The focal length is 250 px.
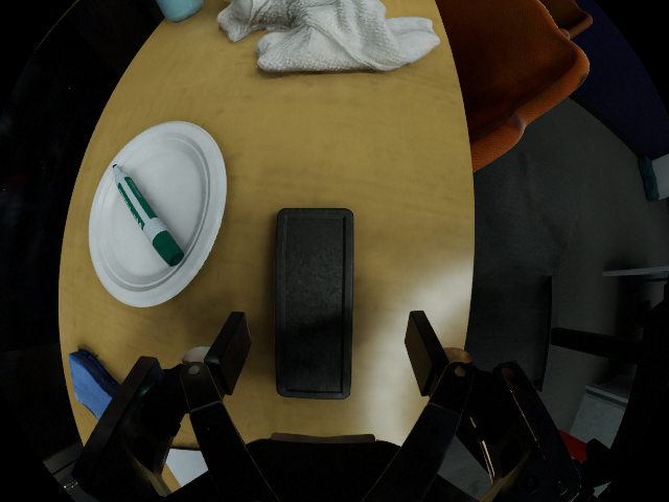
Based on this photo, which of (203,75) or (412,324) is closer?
(412,324)

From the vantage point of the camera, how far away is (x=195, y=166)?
0.609 feet

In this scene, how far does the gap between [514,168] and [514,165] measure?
20 mm

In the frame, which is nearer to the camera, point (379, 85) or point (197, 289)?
point (197, 289)

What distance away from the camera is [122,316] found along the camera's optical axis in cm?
17.1

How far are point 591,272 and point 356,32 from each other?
5.914 ft

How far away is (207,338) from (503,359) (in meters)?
1.227

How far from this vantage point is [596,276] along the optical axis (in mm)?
954

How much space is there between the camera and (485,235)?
0.955 m

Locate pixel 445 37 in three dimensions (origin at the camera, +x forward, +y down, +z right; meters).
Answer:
(0.215, -0.279, 0.145)

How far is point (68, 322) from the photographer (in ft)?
0.543

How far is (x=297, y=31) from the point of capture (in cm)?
17.3

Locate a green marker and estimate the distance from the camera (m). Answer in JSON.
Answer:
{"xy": [143, 210], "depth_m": 0.157}

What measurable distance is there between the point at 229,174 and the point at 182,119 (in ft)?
0.311

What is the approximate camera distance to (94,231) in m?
0.165

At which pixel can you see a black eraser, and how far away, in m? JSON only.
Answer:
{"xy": [309, 265], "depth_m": 0.155}

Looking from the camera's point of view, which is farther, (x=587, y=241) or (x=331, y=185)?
(x=587, y=241)

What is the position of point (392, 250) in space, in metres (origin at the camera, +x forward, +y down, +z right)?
(0.183, 0.000, 0.044)

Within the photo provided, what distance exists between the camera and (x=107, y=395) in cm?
13.8
